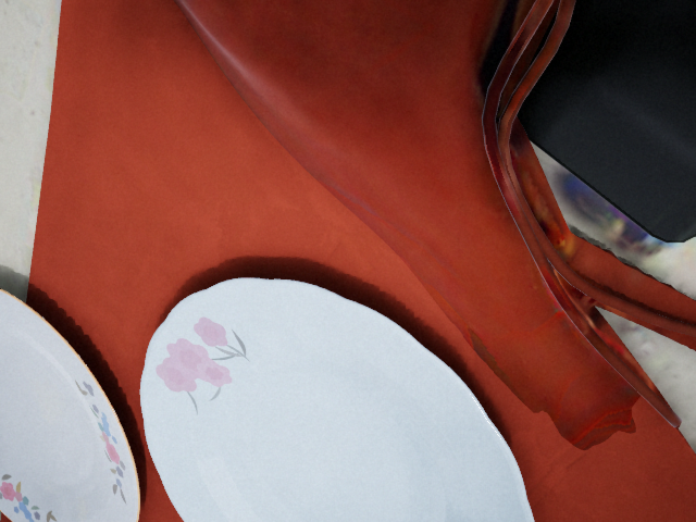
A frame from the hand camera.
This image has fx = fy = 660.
[INFO] the spot at pixel 106,49 z distance from camera: 245 millimeters
[INFO] the spot at pixel 323,433 camera range: 258 millimeters
[INFO] line length the spot at pixel 445,432 to the spot at pixel 635,462: 59 millimeters
[INFO] the spot at pixel 445,432 z-depth: 219 millimeters
[INFO] point-to-point distance the spot at pixel 244,465–the spot at pixel 106,49: 180 millimeters
[INFO] est. distance the spot at pixel 531,188 to the spot at pixel 171,17: 136 millimeters
[INFO] the spot at pixel 171,17 depth from viewpoint: 226 millimeters
